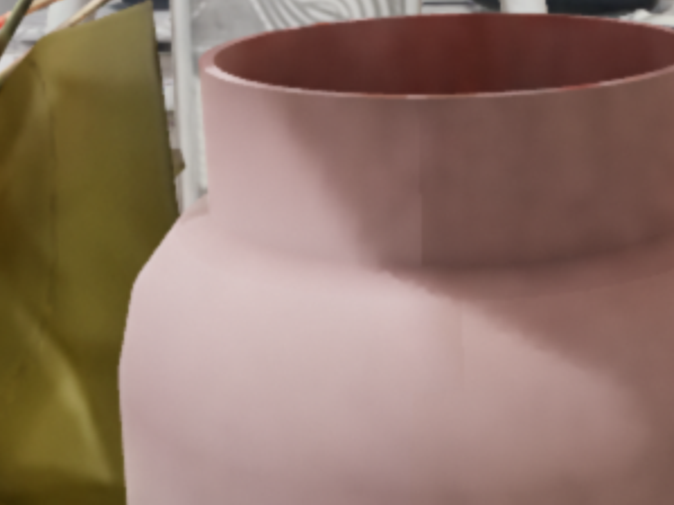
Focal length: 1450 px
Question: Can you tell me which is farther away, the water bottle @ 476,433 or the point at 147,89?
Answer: the point at 147,89

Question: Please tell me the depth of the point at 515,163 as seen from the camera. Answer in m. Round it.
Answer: 0.17 meters

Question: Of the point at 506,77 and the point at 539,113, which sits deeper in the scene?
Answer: the point at 506,77

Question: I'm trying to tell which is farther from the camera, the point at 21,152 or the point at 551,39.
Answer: the point at 21,152

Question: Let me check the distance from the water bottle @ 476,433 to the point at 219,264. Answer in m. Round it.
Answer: 0.04 meters

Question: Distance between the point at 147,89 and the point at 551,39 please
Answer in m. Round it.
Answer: 0.07 meters

